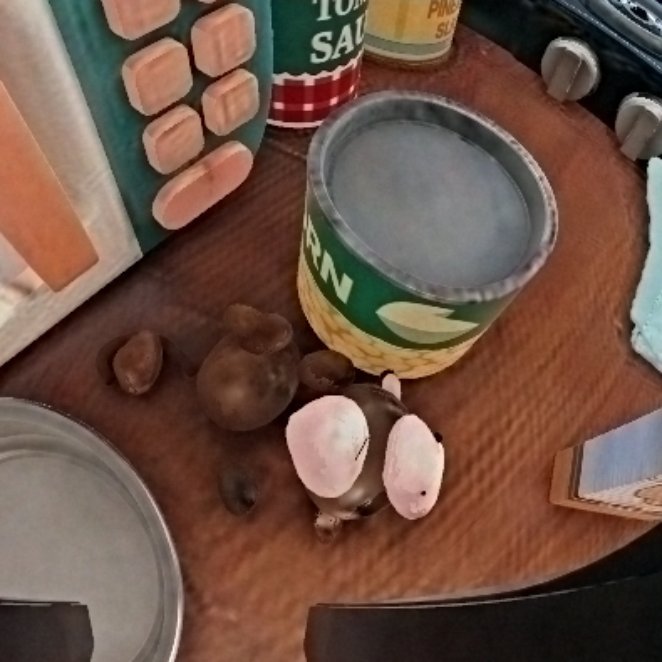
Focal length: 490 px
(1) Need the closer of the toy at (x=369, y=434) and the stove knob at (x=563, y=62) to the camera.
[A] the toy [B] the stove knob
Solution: [A] the toy
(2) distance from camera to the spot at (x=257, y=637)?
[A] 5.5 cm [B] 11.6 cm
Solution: [B] 11.6 cm
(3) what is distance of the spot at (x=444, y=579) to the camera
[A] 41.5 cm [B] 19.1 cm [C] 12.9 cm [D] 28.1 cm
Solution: [C] 12.9 cm
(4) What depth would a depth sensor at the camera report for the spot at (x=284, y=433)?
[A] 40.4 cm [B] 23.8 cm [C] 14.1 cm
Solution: [C] 14.1 cm
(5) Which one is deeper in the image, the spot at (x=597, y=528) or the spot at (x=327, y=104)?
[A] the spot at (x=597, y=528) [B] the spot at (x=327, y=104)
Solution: [B] the spot at (x=327, y=104)
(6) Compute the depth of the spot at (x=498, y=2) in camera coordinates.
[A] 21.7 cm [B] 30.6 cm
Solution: [A] 21.7 cm
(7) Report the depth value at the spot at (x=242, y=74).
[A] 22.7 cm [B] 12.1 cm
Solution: [B] 12.1 cm
